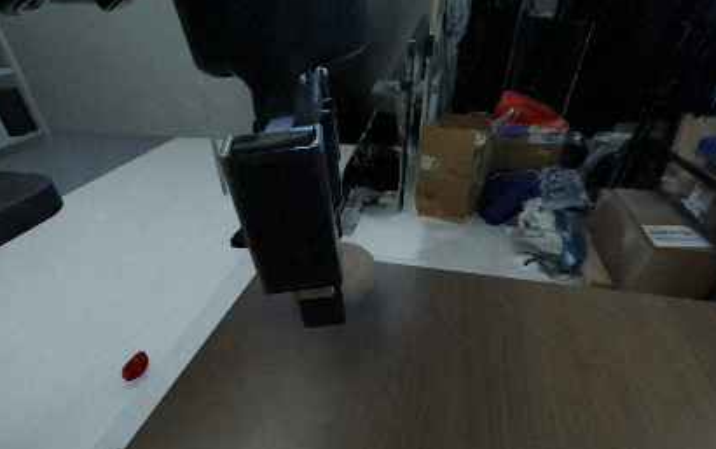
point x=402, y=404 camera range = 0.163m
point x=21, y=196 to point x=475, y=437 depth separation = 0.051m
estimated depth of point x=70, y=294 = 1.283m
